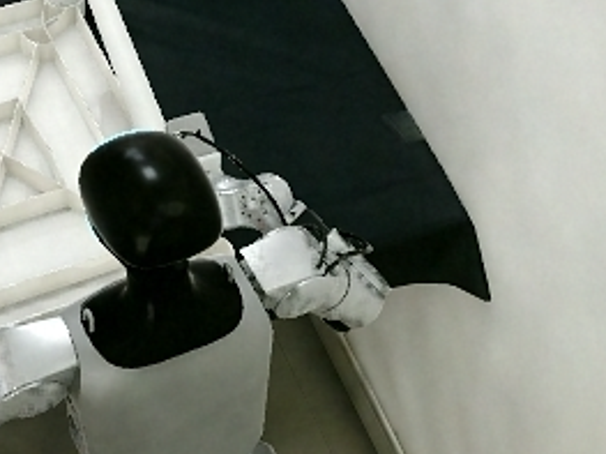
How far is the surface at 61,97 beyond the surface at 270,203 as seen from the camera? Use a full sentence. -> The extra depth of the surface at 61,97 over the surface at 270,203 is 1.4 ft.
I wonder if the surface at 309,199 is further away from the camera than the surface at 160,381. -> Yep.
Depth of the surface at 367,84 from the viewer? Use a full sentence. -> In this image, the depth of the surface at 367,84 is roughly 7.3 ft.
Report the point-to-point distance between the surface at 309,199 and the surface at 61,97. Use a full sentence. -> The segment joining the surface at 309,199 and the surface at 61,97 has a length of 1.3 ft.
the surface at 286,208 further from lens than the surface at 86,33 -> Nope.
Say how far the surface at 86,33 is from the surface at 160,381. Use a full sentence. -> The 3D distance between the surface at 86,33 and the surface at 160,381 comes to 2.8 ft.
